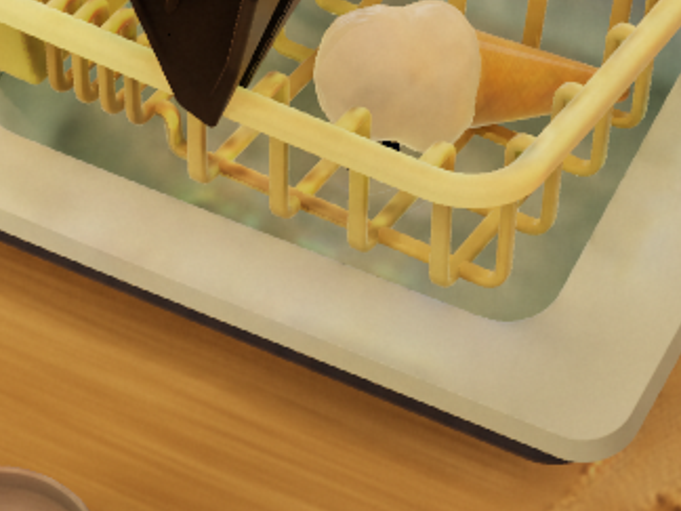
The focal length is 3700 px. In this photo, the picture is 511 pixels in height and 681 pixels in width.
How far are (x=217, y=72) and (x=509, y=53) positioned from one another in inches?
4.27

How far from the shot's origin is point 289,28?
109.9 centimetres

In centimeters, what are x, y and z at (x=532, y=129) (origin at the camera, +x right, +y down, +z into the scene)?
(5.6, -3.7, 107.6)

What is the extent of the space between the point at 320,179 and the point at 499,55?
2.35 inches

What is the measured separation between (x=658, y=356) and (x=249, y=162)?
159 millimetres

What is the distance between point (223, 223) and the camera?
3.295 feet

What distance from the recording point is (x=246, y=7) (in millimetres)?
902

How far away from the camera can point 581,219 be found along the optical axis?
1.060m

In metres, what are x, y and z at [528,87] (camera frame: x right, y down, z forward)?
(0.052, -0.046, 1.023)

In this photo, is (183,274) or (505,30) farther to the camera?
(505,30)

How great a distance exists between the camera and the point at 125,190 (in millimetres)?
1012

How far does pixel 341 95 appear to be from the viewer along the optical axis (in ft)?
3.296

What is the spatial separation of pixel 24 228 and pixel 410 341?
11.4 cm

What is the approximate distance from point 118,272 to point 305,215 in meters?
0.080

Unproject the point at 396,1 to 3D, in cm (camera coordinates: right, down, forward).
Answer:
(1.7, -7.6, 110.1)

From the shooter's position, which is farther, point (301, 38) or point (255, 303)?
point (301, 38)

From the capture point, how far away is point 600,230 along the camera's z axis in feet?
3.267

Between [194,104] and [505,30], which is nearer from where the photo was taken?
[194,104]

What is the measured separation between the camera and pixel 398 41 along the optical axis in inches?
39.45

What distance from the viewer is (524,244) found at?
1057 millimetres
